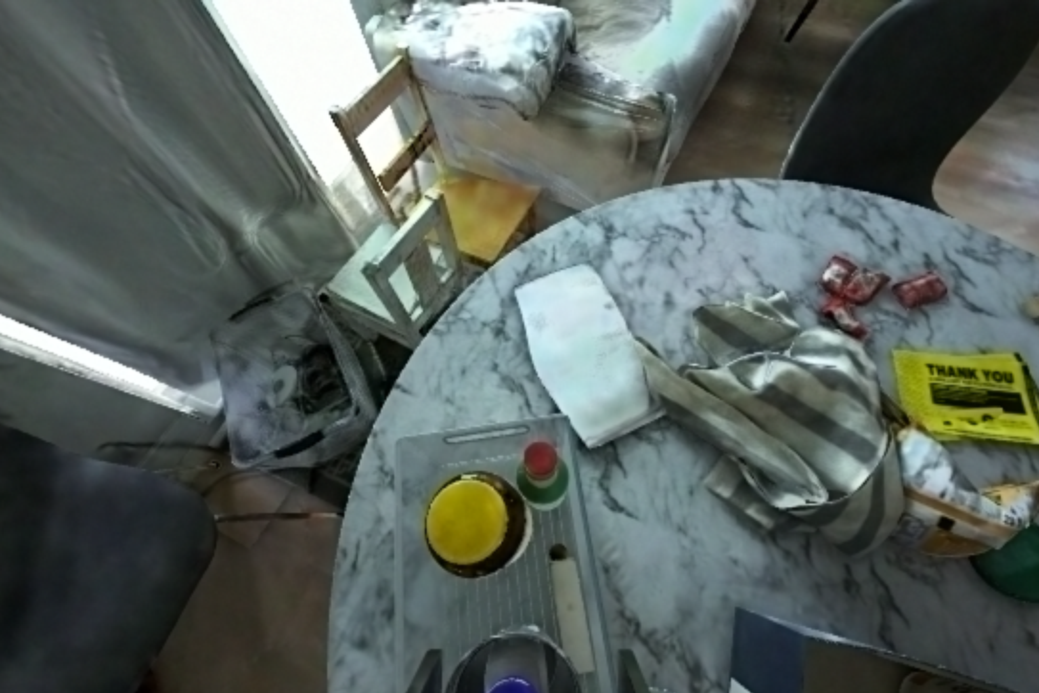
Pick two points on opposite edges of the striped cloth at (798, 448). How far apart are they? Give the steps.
Actual size ≈ 29.4 cm
Edges: (725, 302), (853, 558)
Apparent size = √((853 - 725)² + (558 - 302)²) = 286 px
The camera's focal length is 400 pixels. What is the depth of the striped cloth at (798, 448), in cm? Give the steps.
Depth = focal length × actual size / apparent size = 400 × 29.4 / 286 = 41.1 cm
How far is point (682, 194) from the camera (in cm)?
59.4
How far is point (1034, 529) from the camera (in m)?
0.408
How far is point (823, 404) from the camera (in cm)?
41.4
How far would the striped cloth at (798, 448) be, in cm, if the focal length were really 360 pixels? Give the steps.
Depth = focal length × actual size / apparent size = 360 × 29.4 / 286 = 37.0 cm
